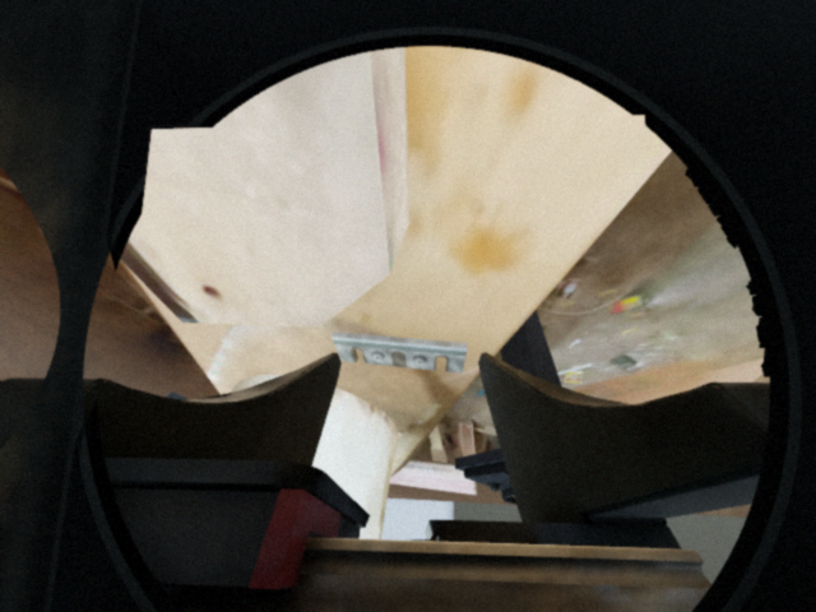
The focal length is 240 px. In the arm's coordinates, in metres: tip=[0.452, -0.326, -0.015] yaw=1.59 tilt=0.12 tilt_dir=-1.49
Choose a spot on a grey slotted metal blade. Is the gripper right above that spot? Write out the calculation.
Grey slotted metal blade: at (389, 348)
Spot straight below the gripper: (409, 344)
Error right in the picture ≈ -0.013 m
Error up in the picture ≈ -0.007 m
Picture right, in the arm's axes = (cos(yaw), sin(yaw)) = (cos(1.59), sin(1.59)) = (-0.019, 1.000)
Picture up, in the arm's axes = (-sin(yaw), cos(yaw)) = (-1.000, -0.019)
Move = error right × picture right + error up × picture up = -0.013 × (-0.019, 1.000) + (-0.007) × (-1.000, -0.019) = (0.007, -0.013) m
Goal = tip + move = (0.452, -0.326) + (0.007, -0.013) = (0.459, -0.339) m
Length of the move = √(0.007² + (-0.013)²) = 0.015 m
Lined up (within 0.02 m)? 0.015 < 0.02, so yes
